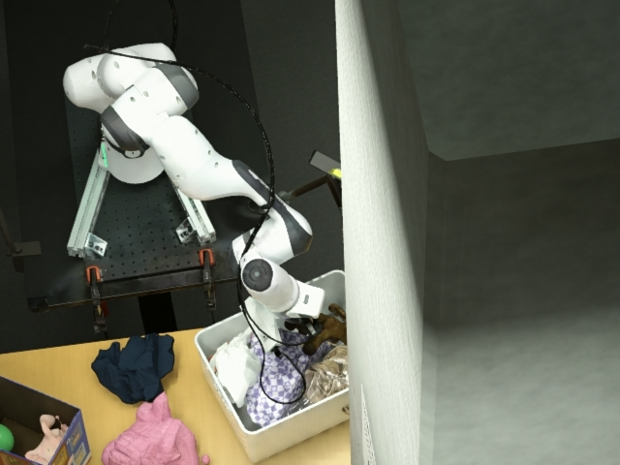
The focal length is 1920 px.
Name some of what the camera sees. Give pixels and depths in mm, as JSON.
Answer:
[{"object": "dark blue cloth", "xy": [148, 354], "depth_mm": 4346}, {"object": "white basket", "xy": [260, 440], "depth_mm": 4205}]

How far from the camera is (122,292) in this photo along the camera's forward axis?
445.7 centimetres

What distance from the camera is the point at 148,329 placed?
4.728m

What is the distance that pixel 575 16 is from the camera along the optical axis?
115.95 inches

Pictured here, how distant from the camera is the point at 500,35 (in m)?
2.957

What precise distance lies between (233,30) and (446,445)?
8.631 feet

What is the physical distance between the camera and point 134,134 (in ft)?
12.991

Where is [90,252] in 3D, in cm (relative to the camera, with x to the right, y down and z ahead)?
(-51.4, 4.7, 448.6)

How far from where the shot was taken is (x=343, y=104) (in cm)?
292.5

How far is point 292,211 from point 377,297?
132.0 cm

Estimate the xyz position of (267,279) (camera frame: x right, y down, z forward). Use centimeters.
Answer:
(-8.8, 9.8, 400.5)

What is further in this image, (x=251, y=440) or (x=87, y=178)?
(x=87, y=178)

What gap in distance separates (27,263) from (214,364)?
0.546 meters

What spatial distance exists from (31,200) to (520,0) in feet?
6.559

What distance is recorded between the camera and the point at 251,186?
400.8 cm

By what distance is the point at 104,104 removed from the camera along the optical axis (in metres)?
4.294

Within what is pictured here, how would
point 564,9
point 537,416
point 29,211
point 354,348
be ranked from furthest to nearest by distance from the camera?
1. point 29,211
2. point 354,348
3. point 564,9
4. point 537,416

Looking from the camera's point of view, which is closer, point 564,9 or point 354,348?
point 564,9
